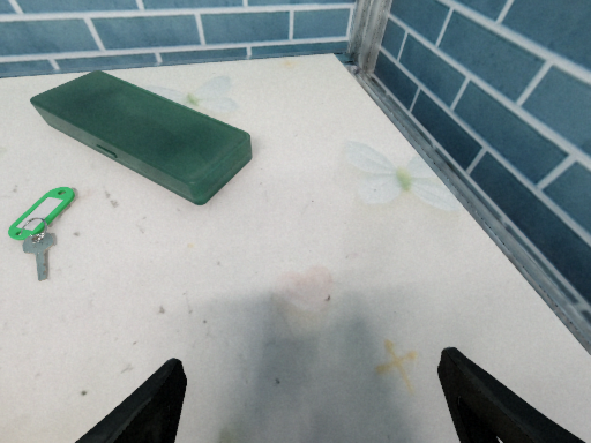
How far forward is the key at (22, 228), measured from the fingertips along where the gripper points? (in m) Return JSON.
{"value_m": 0.094}
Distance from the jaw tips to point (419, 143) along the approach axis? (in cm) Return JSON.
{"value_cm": 22.7}
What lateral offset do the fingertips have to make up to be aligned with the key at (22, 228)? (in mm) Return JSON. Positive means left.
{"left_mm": 192}
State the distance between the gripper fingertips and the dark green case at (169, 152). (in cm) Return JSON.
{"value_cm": 17.8}
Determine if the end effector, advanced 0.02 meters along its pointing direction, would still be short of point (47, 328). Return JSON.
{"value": true}
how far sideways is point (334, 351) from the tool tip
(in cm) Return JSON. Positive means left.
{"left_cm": -1.7}
